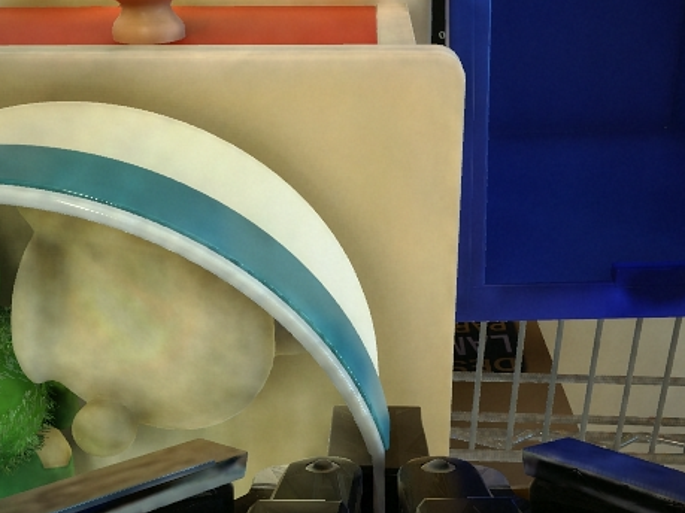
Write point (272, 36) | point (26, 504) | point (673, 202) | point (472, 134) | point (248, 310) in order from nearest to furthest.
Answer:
point (26, 504) < point (248, 310) < point (272, 36) < point (472, 134) < point (673, 202)

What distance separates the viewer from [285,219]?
0.532 feet

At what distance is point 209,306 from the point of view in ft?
0.528

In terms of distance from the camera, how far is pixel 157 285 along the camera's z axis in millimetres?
162

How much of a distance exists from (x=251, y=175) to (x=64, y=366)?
5.3 cm

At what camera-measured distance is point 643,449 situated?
1371 mm

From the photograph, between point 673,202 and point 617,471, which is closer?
point 617,471

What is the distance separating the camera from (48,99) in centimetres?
18.2

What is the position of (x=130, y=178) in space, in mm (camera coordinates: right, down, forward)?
(-32, -12, 137)

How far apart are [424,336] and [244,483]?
0.060 metres

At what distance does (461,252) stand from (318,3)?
0.091 m

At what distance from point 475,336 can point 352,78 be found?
3.096 feet

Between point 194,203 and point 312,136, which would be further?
point 312,136

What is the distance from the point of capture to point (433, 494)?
11.7cm

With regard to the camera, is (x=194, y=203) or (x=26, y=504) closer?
(x=26, y=504)

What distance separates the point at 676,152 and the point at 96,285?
0.293m

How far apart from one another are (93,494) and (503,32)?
322mm

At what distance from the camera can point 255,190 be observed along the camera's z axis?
0.163m

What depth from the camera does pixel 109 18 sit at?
254mm

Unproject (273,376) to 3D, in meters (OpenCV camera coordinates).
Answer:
(-0.016, 0.028, 0.206)

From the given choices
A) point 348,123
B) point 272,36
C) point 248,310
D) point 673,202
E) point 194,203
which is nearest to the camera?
point 194,203

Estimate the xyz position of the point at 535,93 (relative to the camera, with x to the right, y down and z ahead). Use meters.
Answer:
(0.087, -0.074, 0.399)

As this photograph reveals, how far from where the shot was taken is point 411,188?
18.8 cm
